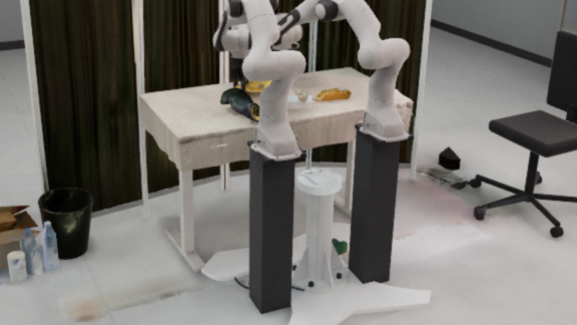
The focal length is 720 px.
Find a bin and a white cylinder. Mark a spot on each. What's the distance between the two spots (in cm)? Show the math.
Bin: pixel (75, 236), depth ≈ 339.8 cm
White cylinder: pixel (17, 277), depth ≈ 325.2 cm
Gap across the image ≈ 26.9 cm
Depth gap = 339.8 - 325.2 = 14.6 cm
Straight-line distance = sqrt(gap across the image^2 + depth gap^2) = sqrt(26.9^2 + 14.6^2) = 30.6 cm
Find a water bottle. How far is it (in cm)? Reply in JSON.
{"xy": [51, 262], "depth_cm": 334.0}
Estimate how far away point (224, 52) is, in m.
3.88
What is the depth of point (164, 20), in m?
3.56
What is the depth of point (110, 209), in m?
3.70
